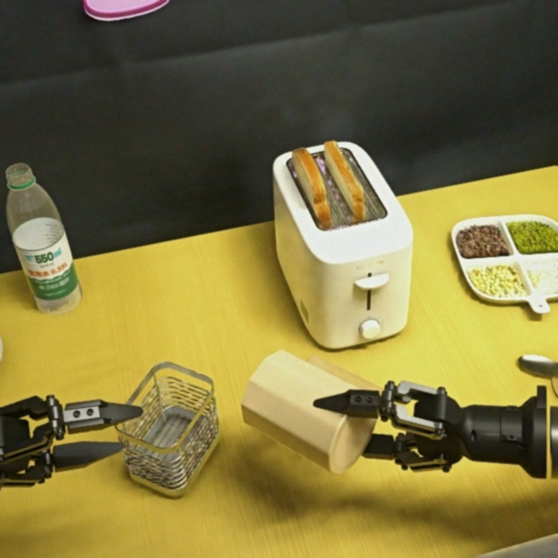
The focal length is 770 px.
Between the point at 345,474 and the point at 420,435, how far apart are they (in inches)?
8.37

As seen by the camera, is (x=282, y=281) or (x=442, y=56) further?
(x=442, y=56)

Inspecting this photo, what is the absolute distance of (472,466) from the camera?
86.1 cm

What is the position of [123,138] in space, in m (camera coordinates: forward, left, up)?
(1.107, 0.225, 0.204)

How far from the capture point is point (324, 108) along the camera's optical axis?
1230 millimetres

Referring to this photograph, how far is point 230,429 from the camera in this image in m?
0.904

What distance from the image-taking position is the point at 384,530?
0.809 metres

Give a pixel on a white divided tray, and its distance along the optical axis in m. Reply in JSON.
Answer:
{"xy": [538, 306], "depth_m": 1.001}

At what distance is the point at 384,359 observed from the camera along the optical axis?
38.32 inches

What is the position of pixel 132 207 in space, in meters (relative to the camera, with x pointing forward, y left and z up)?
(1.221, 0.233, 0.115)

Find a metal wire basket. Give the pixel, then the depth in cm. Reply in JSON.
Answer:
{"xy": [181, 445], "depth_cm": 88.1}

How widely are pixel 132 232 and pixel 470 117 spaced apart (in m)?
0.653

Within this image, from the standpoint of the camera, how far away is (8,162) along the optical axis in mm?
1064

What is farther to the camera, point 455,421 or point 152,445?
point 152,445

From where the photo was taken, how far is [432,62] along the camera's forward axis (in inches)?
48.81

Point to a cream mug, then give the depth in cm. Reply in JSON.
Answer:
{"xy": [289, 411], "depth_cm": 68.9}

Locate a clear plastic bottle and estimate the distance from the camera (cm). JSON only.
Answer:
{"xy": [30, 224], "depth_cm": 92.5}

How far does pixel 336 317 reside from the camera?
0.933 metres

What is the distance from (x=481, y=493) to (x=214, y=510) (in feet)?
0.960

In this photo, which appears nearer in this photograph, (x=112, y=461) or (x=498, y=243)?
(x=112, y=461)

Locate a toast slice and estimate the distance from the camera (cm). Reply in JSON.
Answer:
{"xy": [302, 164], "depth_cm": 91.8}

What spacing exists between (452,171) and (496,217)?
0.415 metres
